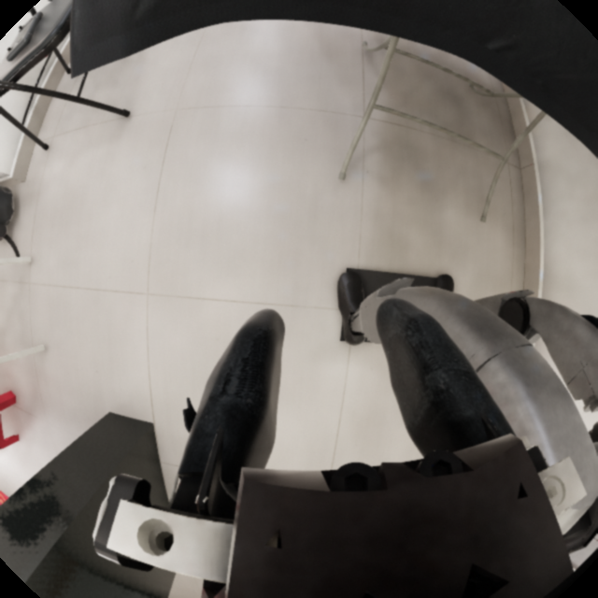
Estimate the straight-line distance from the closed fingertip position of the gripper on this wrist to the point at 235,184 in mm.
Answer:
712

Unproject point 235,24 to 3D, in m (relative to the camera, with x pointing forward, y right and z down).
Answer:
(0.644, -0.242, -1.053)

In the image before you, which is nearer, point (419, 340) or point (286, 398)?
point (419, 340)

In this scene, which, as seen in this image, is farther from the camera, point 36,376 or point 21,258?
point 36,376

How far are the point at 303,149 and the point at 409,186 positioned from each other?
336 mm

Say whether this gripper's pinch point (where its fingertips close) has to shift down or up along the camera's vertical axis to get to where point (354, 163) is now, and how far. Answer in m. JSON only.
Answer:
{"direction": "up", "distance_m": 0.398}

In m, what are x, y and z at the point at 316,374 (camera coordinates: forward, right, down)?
(0.764, 0.050, 0.217)

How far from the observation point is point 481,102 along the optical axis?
0.712 meters

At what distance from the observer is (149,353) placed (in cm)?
73.6

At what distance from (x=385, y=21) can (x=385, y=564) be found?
175 mm

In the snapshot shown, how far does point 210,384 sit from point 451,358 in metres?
0.061

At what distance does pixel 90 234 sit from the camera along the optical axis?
2.276 ft

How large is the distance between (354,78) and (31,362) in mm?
1635

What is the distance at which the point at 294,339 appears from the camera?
2.467 feet

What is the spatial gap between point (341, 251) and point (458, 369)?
701mm

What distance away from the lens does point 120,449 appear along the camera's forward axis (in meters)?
0.572

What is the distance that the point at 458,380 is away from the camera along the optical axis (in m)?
0.054

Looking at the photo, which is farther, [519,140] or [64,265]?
[64,265]

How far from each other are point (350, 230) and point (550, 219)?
0.748 m

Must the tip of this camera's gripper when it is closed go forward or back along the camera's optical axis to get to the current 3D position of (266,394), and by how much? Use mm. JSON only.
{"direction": "back", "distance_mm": 43}

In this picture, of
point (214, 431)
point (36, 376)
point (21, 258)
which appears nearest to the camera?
point (214, 431)

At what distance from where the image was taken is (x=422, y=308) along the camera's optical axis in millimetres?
296

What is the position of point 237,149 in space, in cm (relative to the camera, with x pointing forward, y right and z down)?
(69.9, -17.8, -43.4)

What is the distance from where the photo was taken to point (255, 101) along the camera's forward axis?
2.250 feet

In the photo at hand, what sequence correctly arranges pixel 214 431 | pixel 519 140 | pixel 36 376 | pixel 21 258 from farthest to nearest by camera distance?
pixel 36 376 > pixel 21 258 > pixel 519 140 > pixel 214 431

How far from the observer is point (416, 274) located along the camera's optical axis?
753 mm

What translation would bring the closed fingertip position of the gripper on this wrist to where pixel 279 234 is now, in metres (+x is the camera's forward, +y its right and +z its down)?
(0.622, -0.065, -0.181)
